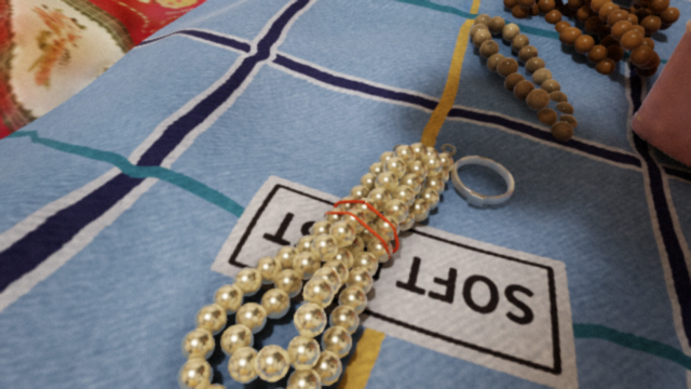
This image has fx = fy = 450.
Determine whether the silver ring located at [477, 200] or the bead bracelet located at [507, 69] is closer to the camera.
The silver ring, it seems.
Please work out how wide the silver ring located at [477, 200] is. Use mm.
Around 22 mm, I'd say.
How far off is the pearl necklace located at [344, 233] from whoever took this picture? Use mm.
It's 117 mm away.
